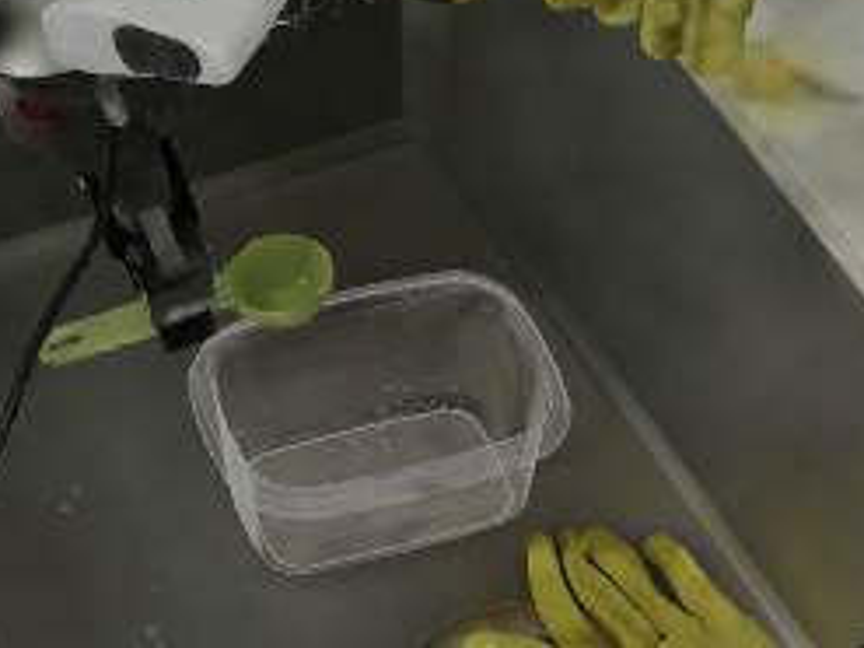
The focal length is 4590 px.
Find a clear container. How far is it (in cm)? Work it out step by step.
Location: (323, 474)
Endpoints: (217, 465), (559, 370)
Size in pixels = sqrt((559 - 217)^2 + (465 - 370)^2) = 355 px
Real size: about 15.6 cm
Depth = focal length * real size / size in pixels = 4590 * 15.6 / 355 = 201.7 cm
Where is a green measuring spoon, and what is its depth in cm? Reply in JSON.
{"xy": [299, 278], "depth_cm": 178.9}
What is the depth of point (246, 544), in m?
2.015
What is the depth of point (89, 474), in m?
2.038
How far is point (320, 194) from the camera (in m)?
2.178
